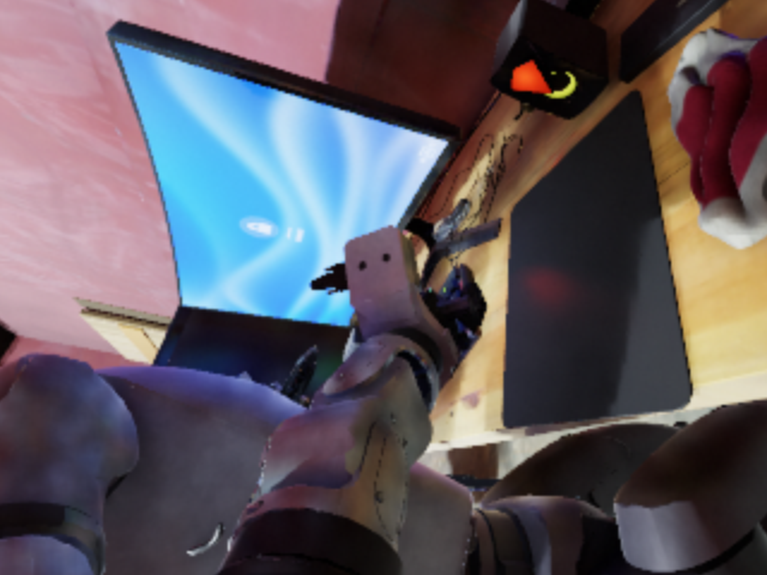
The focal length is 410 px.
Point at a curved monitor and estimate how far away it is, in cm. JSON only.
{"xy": [293, 180], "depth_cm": 57.3}
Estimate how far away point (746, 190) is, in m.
0.21
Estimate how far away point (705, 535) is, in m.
0.27
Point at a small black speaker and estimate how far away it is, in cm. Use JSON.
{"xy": [564, 68], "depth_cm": 38.8}
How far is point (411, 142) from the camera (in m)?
0.50
